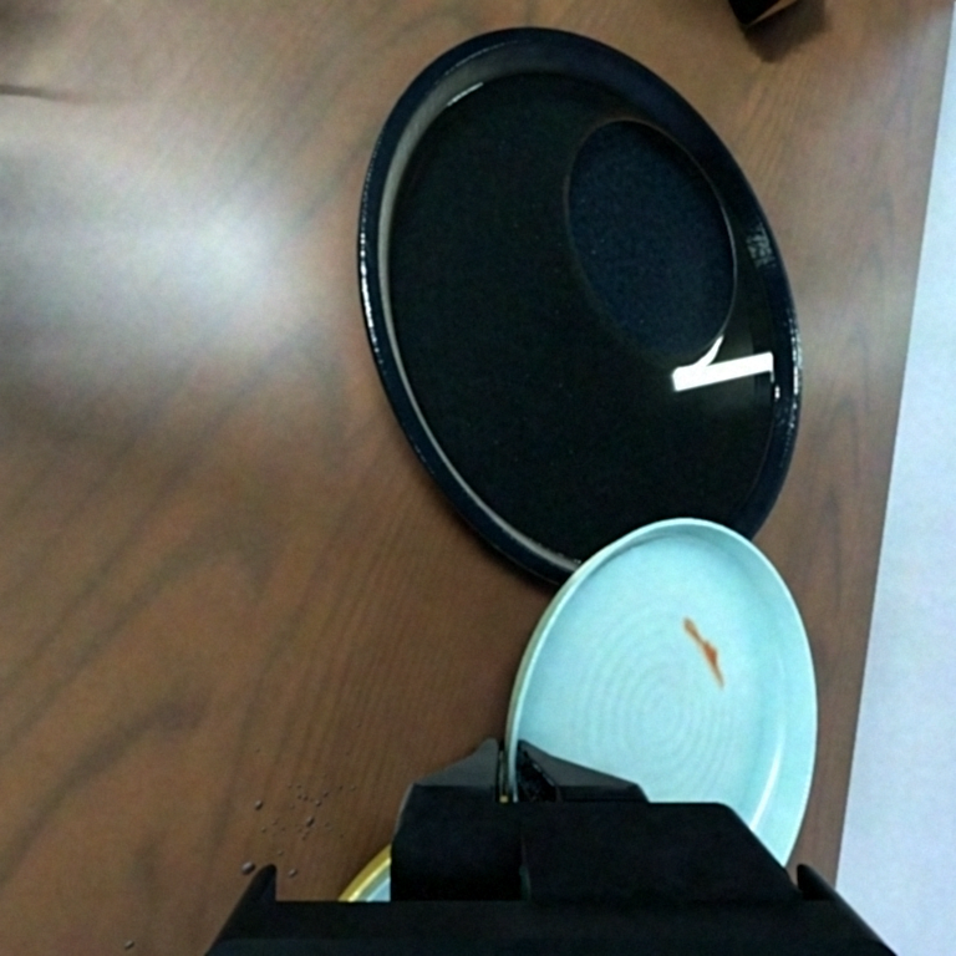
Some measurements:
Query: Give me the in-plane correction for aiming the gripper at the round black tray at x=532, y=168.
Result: right: 21mm and up: 301mm
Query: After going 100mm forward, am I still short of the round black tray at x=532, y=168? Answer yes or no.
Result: no
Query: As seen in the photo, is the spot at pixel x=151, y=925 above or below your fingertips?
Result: below
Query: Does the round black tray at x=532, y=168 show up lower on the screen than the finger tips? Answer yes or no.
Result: no
